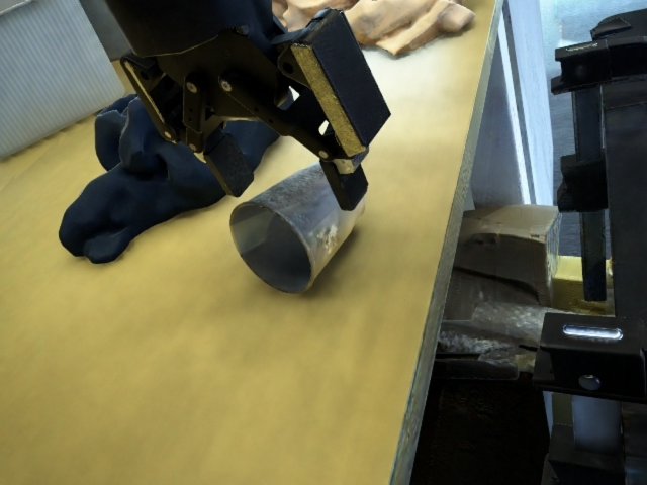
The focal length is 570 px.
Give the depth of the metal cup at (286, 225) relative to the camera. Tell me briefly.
The camera is 0.387 m from the metal cup at (286, 225).
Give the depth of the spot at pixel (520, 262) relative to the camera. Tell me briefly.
The camera is 0.799 m from the spot at pixel (520, 262).
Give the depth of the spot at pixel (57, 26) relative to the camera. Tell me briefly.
The camera is 0.732 m from the spot at pixel (57, 26).
